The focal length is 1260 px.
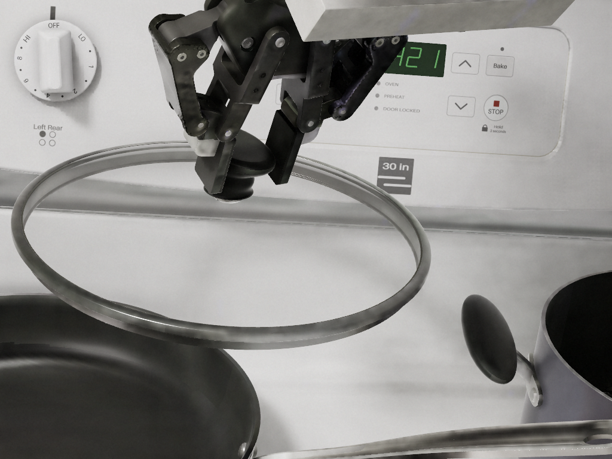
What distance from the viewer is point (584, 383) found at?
0.71 m

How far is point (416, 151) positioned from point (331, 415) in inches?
7.52

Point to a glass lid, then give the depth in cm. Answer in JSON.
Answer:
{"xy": [214, 274], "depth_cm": 62.3}

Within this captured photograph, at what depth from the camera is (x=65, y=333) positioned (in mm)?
870

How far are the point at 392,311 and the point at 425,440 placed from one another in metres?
0.09

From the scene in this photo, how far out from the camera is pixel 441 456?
66.3 cm

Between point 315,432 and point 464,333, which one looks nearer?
point 464,333

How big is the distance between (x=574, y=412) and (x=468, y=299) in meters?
0.10

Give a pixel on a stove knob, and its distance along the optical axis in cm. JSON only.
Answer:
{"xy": [52, 76], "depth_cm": 78.6}

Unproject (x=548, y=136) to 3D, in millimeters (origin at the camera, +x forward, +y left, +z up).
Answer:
(878, -169, 65)

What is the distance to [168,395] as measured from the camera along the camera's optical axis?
2.747 feet

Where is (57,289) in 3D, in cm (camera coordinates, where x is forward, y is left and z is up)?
(62.0, 12.2, -3.0)

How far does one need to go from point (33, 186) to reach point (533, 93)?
1.171ft

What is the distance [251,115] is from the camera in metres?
0.84

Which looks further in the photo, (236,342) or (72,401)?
(72,401)

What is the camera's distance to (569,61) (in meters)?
0.87

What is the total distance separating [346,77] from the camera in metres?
0.66

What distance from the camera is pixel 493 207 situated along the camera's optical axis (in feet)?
2.89

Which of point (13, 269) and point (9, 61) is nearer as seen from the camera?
point (9, 61)
